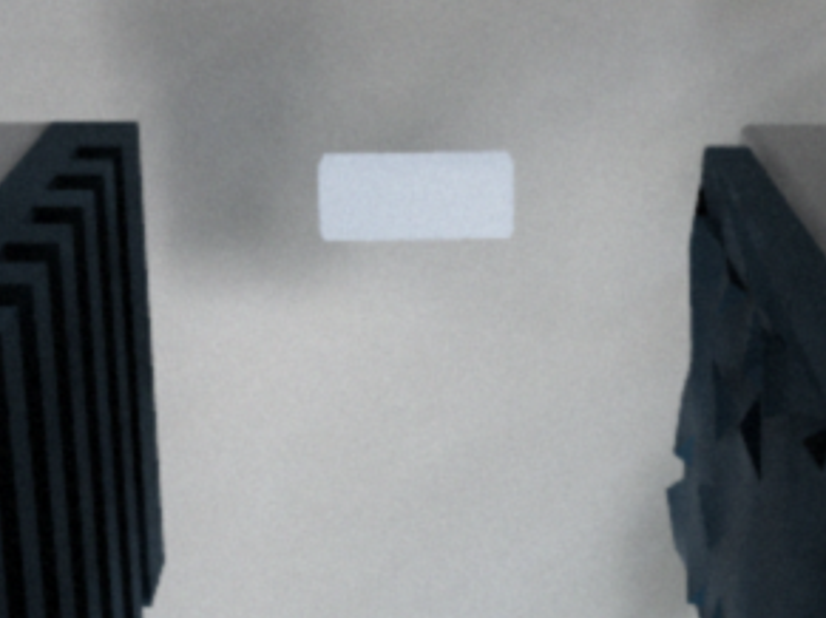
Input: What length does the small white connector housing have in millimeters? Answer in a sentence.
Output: The overall length of the small white connector housing works out to 12 mm.
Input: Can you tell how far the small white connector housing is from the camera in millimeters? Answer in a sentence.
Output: The depth at the small white connector housing is 91 mm.
